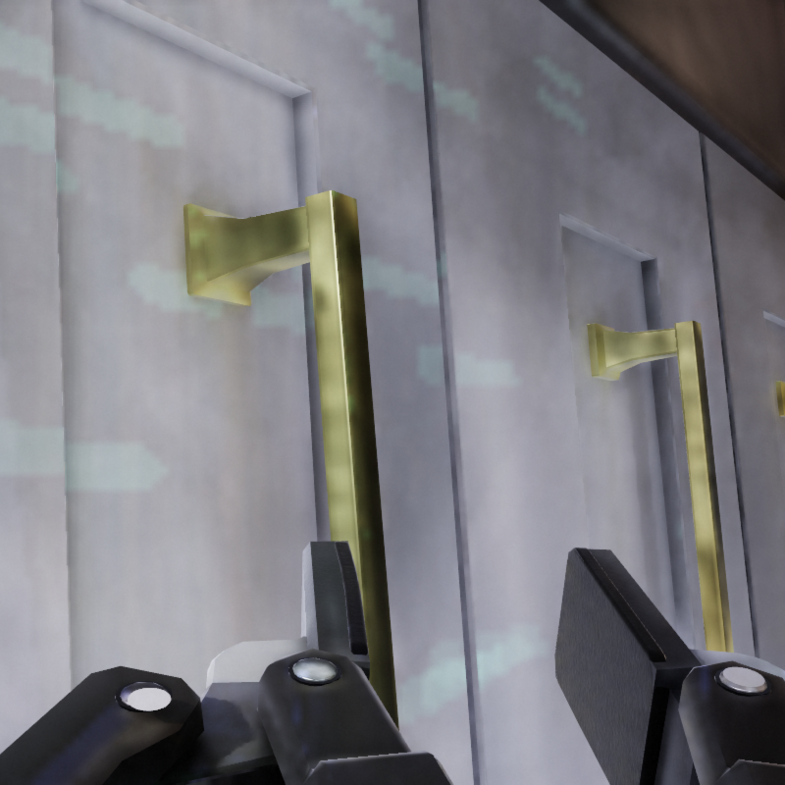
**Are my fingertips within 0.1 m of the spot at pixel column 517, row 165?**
No

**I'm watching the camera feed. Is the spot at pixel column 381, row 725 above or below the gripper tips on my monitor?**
Below

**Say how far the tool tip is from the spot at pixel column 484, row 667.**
0.150 m

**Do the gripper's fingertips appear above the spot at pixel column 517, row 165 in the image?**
No

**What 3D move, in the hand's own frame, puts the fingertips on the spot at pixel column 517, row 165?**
0.057 m right, then 0.049 m up, then 0.220 m forward

